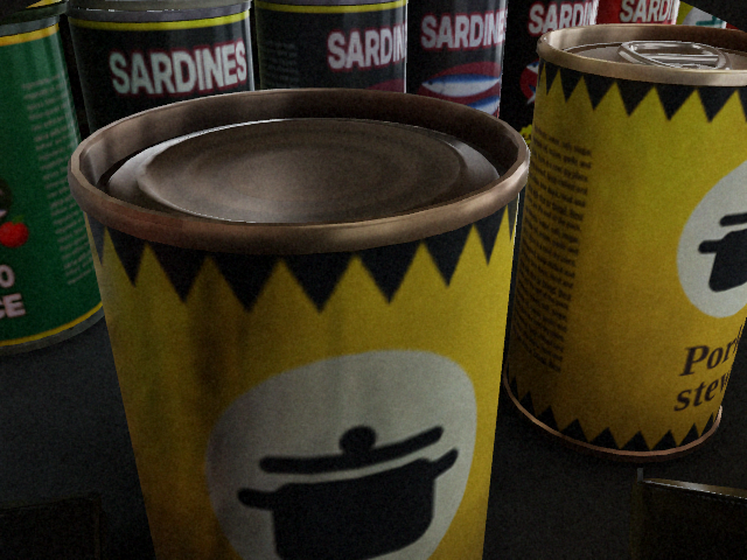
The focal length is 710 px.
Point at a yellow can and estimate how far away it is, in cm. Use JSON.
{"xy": [365, 341], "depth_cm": 6.9}
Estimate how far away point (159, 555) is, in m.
0.10
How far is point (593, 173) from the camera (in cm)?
13.6
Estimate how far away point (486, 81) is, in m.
0.27
